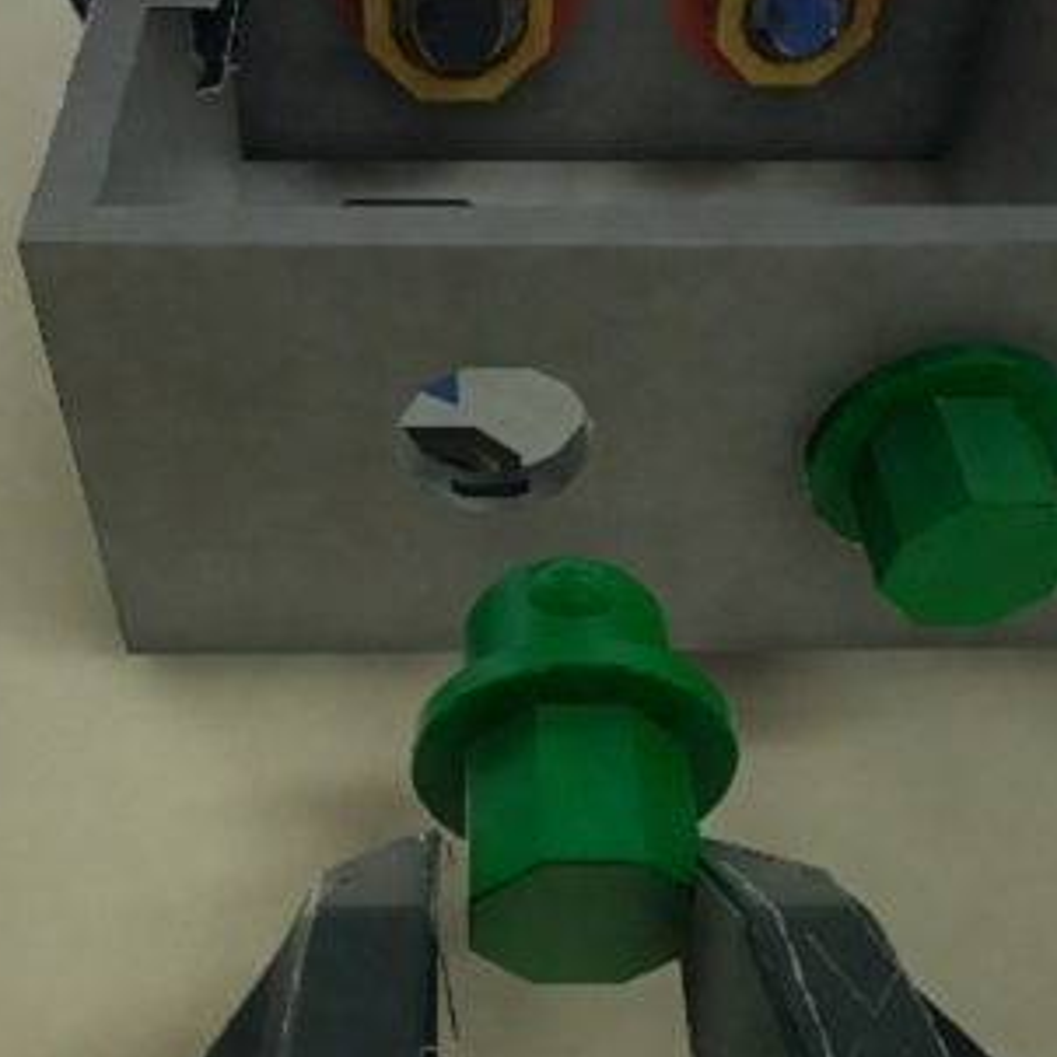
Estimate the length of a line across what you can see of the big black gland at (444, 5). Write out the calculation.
Real size ≈ 1.7 cm
Opposite edges: (399, 5), (521, 5)
Size in pixels = 521 - 399 = 122 px
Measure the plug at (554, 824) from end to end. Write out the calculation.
Real size ≈ 3.3 cm
Opposite edges: (513, 972), (625, 570)
Size in pixels = sqrt((625 - 513)^2 + (972 - 570)^2) = 417 px
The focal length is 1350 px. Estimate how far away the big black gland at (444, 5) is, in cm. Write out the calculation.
Distance = focal length * real size / size in pixels = 1350 * 1.7 / 122 = 18.8 cm
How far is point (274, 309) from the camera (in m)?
0.121
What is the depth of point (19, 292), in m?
0.205
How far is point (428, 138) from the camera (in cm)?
21.9
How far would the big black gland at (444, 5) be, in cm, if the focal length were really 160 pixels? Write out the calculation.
Distance = focal length * real size / size in pixels = 160 * 1.7 / 122 = 2.2 cm
